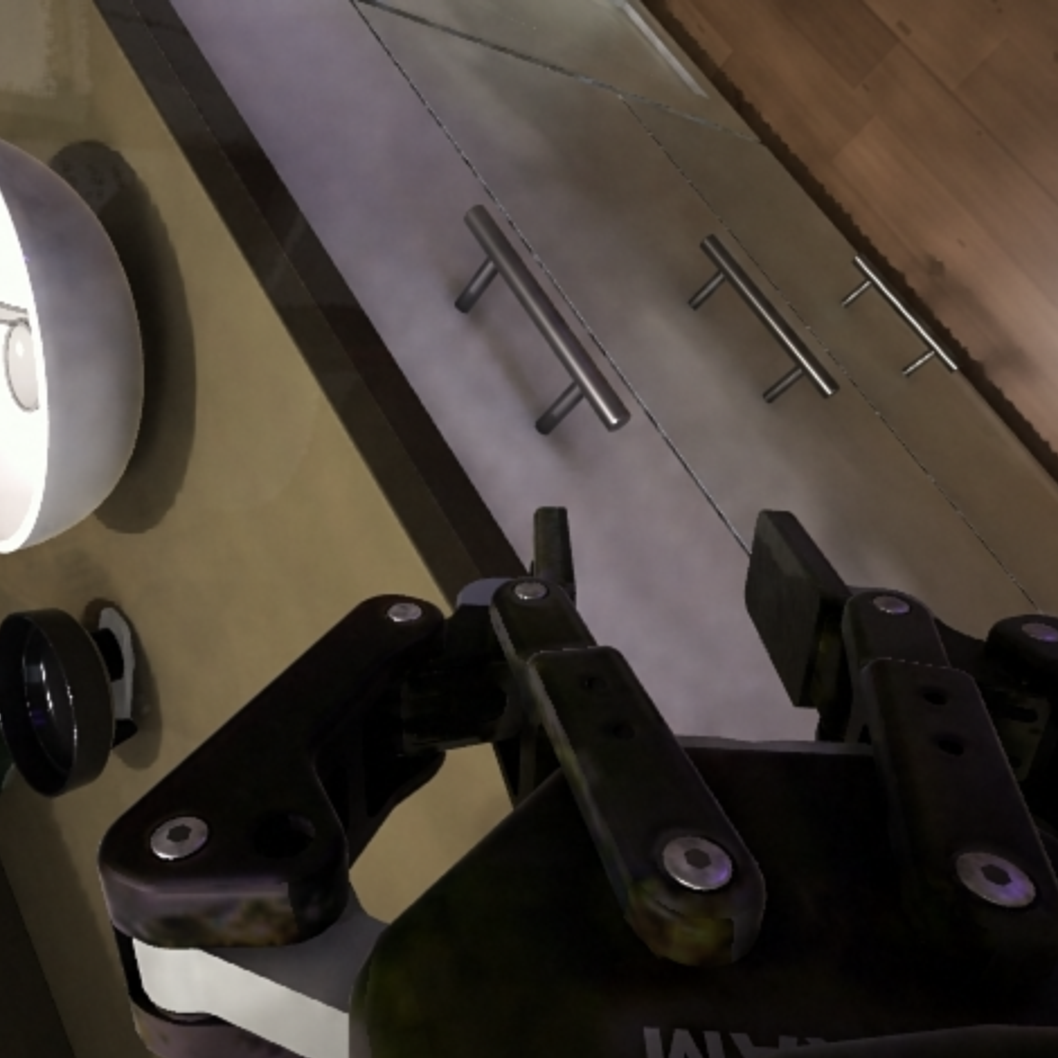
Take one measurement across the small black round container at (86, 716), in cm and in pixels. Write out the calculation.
Physical span ≈ 8.7 cm
Opposite edges: (61, 610), (67, 792)
Apparent span = √((67 − 61)² + (792 − 610)²) = 182 px
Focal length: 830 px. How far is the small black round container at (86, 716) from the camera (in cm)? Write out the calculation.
Depth = focal length × physical span ÷ apparent span = 830 × 8.7 ÷ 182 = 39.7 cm
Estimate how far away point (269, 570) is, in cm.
32.5
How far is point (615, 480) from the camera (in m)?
0.376
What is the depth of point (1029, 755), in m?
0.116
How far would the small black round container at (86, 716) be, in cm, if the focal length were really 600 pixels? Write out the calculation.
Depth = focal length × physical span ÷ apparent span = 600 × 8.7 ÷ 182 = 28.7 cm
